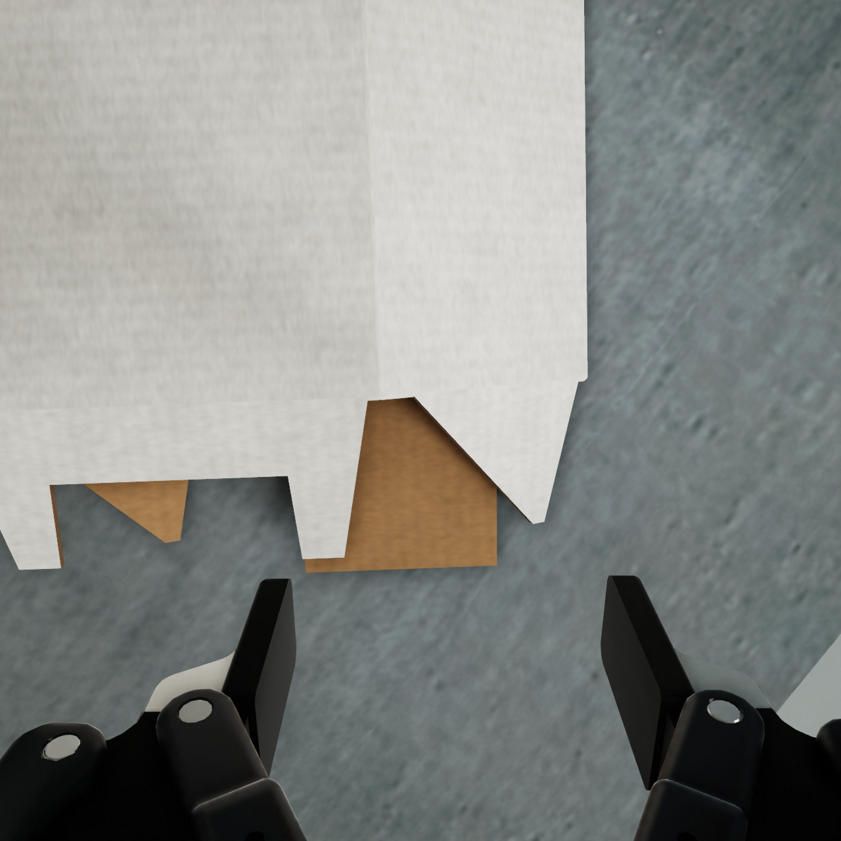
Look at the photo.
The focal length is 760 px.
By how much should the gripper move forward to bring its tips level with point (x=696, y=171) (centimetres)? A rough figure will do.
13
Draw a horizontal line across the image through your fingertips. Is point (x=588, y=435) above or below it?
above
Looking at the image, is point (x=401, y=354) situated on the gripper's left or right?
left
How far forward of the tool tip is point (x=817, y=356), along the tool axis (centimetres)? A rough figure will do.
12
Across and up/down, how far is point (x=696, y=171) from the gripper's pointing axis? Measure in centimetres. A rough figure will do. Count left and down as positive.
[-9, -8]
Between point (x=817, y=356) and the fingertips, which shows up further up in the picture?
point (x=817, y=356)
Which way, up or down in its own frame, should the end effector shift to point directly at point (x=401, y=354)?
up
